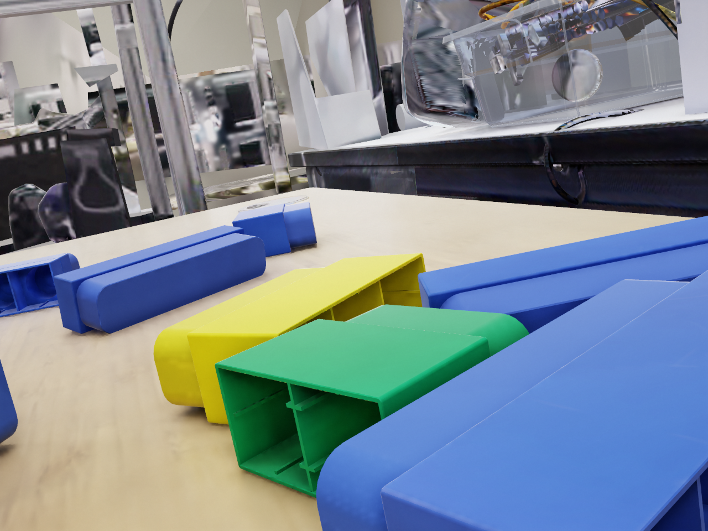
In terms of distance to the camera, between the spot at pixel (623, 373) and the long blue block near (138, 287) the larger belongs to the long blue block near (138, 287).
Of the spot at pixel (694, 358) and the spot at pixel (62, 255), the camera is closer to the spot at pixel (694, 358).
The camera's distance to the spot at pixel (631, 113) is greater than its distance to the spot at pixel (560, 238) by 334 mm.
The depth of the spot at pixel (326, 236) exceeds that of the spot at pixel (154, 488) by 386 mm.
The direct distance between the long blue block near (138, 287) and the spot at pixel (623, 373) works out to 313 mm.
